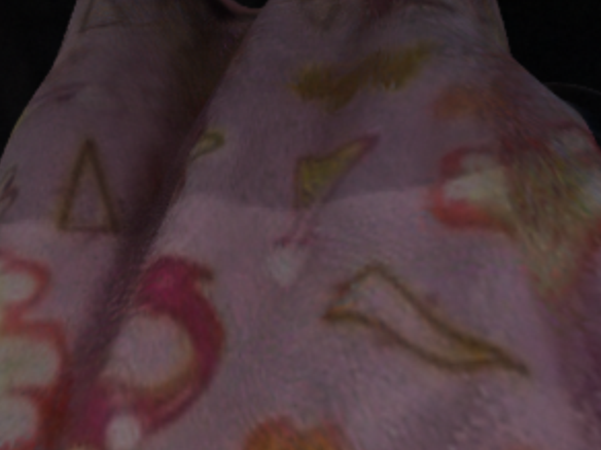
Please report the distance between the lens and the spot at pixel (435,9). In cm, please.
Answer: 46.8
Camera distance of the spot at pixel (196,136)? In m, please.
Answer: 0.420
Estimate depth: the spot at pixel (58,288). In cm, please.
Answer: 35.8
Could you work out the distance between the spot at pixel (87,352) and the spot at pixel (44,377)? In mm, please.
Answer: 19
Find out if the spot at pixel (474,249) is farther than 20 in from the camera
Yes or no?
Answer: no
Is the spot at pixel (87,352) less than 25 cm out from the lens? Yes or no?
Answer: no
